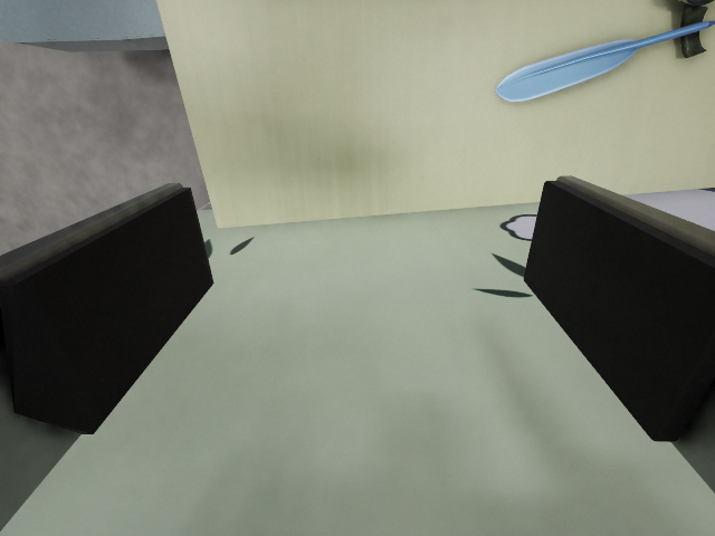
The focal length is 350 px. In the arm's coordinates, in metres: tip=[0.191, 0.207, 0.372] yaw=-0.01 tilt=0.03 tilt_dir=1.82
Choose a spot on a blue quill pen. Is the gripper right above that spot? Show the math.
Blue quill pen: pixel (539, 74)
Where the gripper would land: (371, 136)
Offset right in the picture ~ 0.158 m
Offset up in the picture ~ 0.052 m
Picture right, in the arm's axes = (cos(yaw), sin(yaw)) = (cos(-0.01), sin(-0.01)) = (1.000, -0.010)
Picture up, in the arm's axes = (-sin(yaw), cos(yaw)) = (0.010, 1.000)
Move = offset right * picture right + offset up * picture up = 0.158 * (1.000, -0.010) + 0.052 * (0.010, 1.000) = (0.159, 0.050) m
Goal = tip + move = (0.191, 0.207) + (0.159, 0.050) = (0.350, 0.257) m
Distance to move = sqrt(0.159**2 + 0.050**2) = 0.167 m
Lined up (within 0.02 m)? 0.167 >= 0.02, so no
